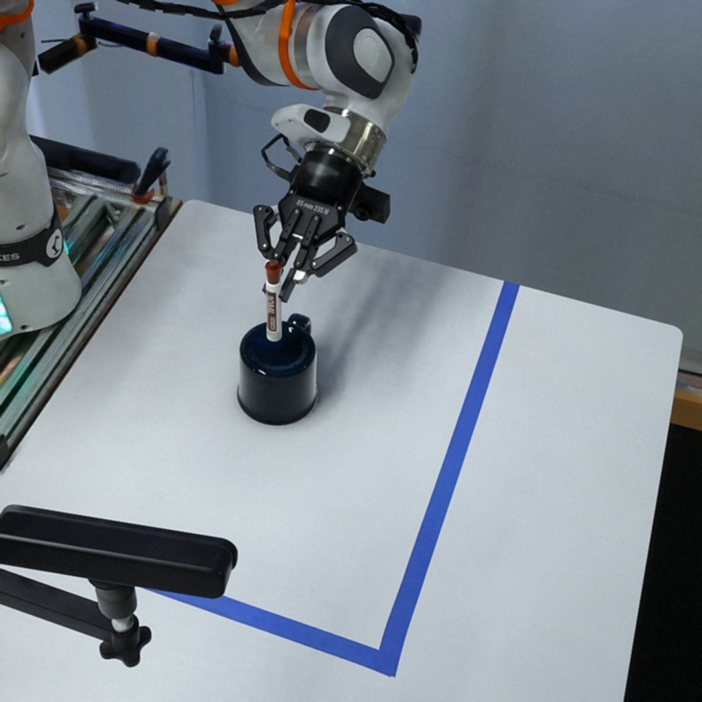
Give me the range from the camera to the dark mug near (267,384).
4.1 feet
Please give distance of the dark mug near (267,384) from the marker near (273,316).
0.3 feet
Distance from pixel (492,404) to pixel (552,522)?
0.6 feet
So how far away from us is pixel (492,404) in this picture?
4.5 feet
Guess how far pixel (552,522) is from the lens.
4.1 feet
is pixel (301,118) further away than 6 feet from cam
Answer yes or no.
no
How far into the scene is the marker near (273,316), counting from the camera?
4.0 feet
